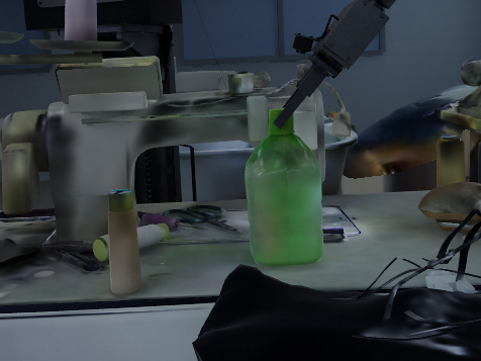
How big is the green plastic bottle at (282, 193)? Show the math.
True size: about 17.1 cm
Opposite edges: (281, 134), (285, 265)
Size in pixels = sqrt((285 - 281)^2 + (265 - 134)^2) = 131 px
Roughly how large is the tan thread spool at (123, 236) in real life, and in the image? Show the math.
True size: about 12.7 cm
Opposite edges: (121, 189), (126, 295)
Size in pixels = sqrt((126 - 121)^2 + (295 - 189)^2) = 106 px
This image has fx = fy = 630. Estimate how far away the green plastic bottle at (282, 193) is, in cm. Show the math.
Distance from the camera = focal length * true size / size in pixels = 630 * 17.1 / 131 = 82.2 cm
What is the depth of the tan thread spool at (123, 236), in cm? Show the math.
Distance from the camera = focal length * true size / size in pixels = 630 * 12.7 / 106 = 75.5 cm
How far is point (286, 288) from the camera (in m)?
0.684
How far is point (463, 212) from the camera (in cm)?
90.6
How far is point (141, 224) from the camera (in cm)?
107.3
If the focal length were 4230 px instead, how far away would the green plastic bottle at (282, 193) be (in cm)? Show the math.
Distance from the camera = focal length * true size / size in pixels = 4230 * 17.1 / 131 = 552.2 cm
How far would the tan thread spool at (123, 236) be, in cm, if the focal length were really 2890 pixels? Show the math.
Distance from the camera = focal length * true size / size in pixels = 2890 * 12.7 / 106 = 346.3 cm
